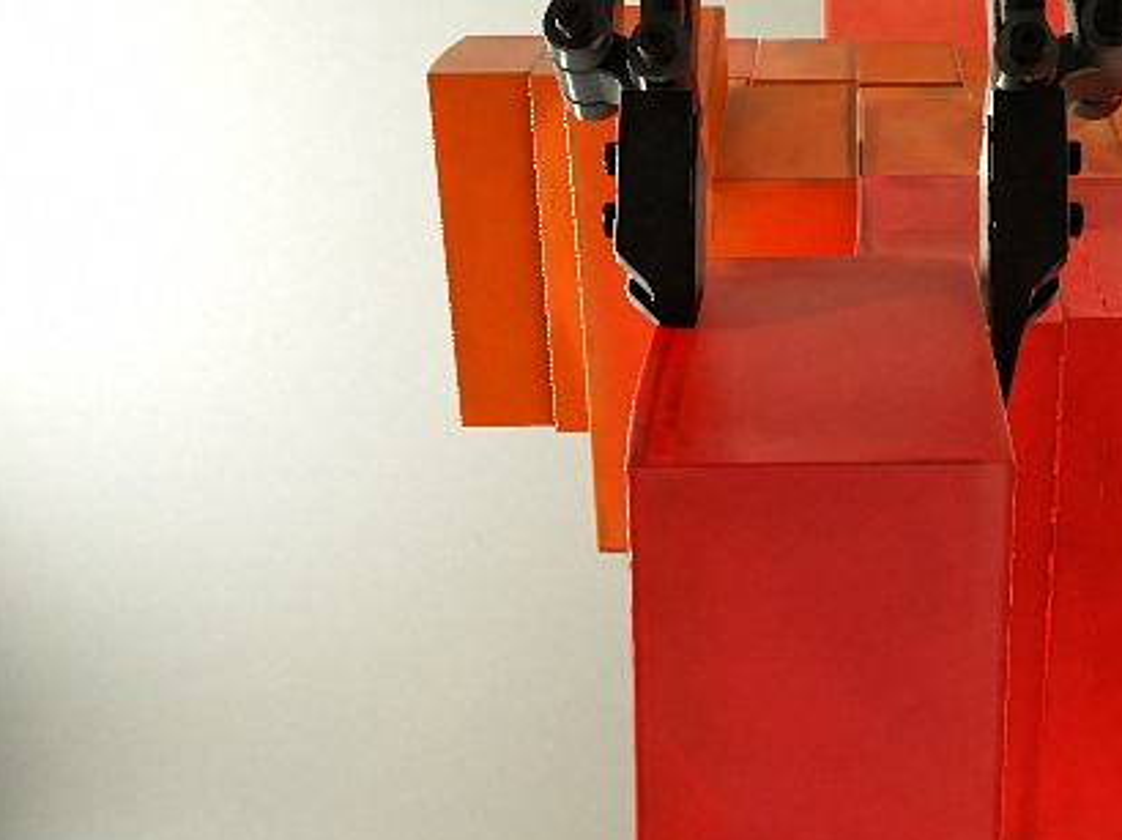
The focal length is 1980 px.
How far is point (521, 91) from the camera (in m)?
0.82
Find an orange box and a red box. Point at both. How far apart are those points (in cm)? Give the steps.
Orange box: pixel (491, 105), depth ≈ 82.2 cm
Red box: pixel (871, 482), depth ≈ 23.6 cm
Gap in the image plane ≈ 25.1 cm
Depth gap = 82.2 − 23.6 = 58.6 cm
Distance = √(gap in the image plane² + depth gap²) = √(25.1² + 58.6²) = 63.7 cm
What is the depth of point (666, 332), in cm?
28.7
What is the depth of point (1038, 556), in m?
0.45
